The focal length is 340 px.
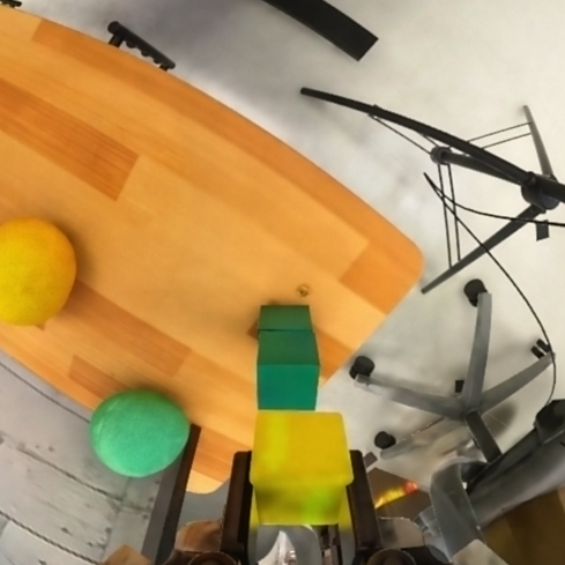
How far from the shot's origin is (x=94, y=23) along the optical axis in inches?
22.17

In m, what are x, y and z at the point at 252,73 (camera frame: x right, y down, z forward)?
(-0.065, -0.449, 0.635)

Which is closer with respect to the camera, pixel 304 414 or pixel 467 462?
pixel 304 414

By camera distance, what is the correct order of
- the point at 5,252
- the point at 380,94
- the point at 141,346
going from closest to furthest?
the point at 5,252 → the point at 141,346 → the point at 380,94

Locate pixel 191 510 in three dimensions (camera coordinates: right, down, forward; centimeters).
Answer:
(-15.4, 37.2, 46.0)

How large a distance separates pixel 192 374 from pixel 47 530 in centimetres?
15.3

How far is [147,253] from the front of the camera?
0.190 metres

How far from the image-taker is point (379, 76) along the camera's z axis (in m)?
0.633

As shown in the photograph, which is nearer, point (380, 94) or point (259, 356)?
point (259, 356)

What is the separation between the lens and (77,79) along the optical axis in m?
0.149

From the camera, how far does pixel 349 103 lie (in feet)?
1.796

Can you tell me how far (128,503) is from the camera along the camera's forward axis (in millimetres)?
195

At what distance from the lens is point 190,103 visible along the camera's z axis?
0.159 meters

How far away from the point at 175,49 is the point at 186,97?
25.31 inches

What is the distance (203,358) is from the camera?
218 millimetres

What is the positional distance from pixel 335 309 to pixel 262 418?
0.367 ft

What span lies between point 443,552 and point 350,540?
864 mm
